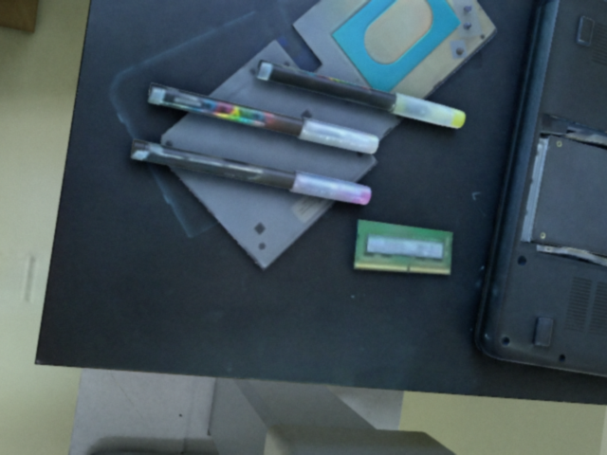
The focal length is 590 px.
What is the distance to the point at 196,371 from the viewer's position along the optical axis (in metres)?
0.347

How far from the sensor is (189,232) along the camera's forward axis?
13.50 inches

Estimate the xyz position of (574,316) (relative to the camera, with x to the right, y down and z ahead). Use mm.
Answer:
(183, 60, 404)

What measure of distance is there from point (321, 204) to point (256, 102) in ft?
0.242

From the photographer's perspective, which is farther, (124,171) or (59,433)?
(59,433)

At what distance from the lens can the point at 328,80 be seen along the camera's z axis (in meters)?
0.355

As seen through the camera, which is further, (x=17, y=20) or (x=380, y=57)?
(x=17, y=20)

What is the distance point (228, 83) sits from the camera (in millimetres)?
345

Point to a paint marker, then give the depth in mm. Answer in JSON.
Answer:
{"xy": [336, 90], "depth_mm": 357}

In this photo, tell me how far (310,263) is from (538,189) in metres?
0.161

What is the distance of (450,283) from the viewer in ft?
1.308

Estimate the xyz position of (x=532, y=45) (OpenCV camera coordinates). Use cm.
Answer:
(15.6, -12.4, 40.5)

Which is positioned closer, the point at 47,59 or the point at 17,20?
the point at 17,20

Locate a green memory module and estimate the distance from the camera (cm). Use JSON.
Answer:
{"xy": [404, 245], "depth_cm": 38.2}

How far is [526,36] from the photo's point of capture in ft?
1.351

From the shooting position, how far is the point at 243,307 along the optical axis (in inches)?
13.95

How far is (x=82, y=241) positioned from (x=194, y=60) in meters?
0.123

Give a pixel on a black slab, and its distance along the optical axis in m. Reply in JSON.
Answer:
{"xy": [593, 199], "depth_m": 0.408}

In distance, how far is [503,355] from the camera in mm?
387

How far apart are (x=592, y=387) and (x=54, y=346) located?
0.373 metres
